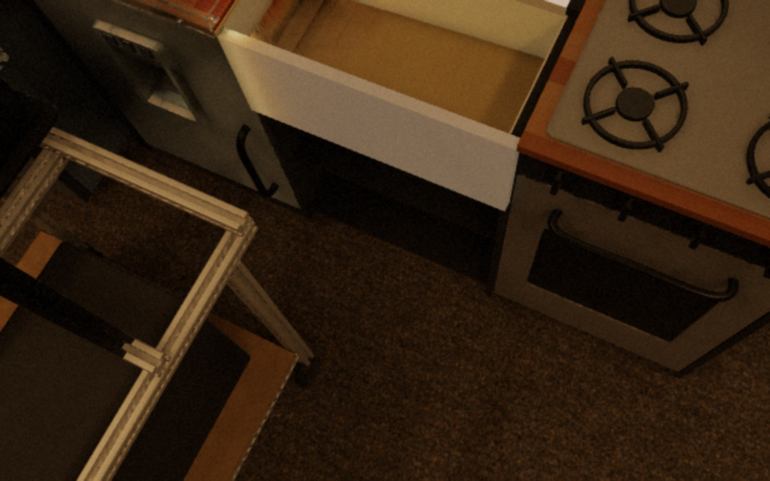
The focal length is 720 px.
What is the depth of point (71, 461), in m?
0.669
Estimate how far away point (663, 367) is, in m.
1.085
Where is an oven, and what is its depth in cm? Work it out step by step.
Position in the image: (561, 265)
Opposite edges: (505, 236), (743, 328)
Span in the image = √((743 − 505)² + (328 − 236)²) = 255 px
Physical span ≈ 29.0 cm
Distance from the camera = focal length × physical span ÷ span in the image = 720 × 29.0 ÷ 255 = 81.9 cm
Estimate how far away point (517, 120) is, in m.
0.683
